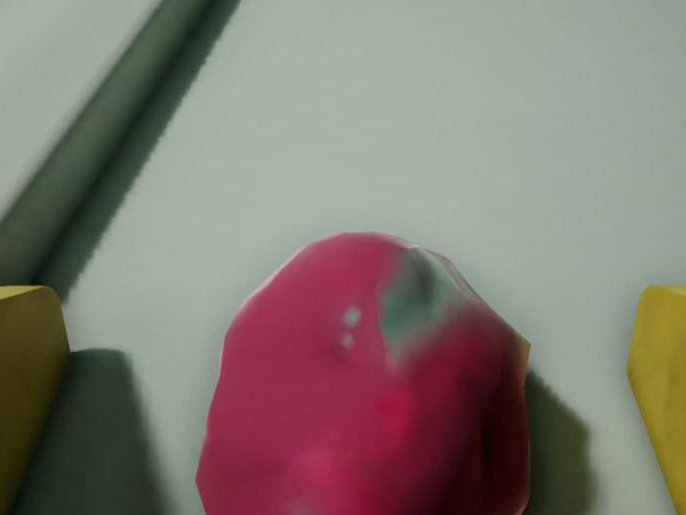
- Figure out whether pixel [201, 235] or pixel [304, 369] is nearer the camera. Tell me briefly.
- Depth-wise, of pixel [304, 369] and pixel [201, 235], the nearer is pixel [304, 369].
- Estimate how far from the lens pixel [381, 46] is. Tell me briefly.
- The distance from the camera to pixel [381, 46] is 15 centimetres.
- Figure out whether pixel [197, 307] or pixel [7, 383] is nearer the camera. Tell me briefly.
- For pixel [7, 383] versus pixel [197, 307], closer to the camera is pixel [7, 383].
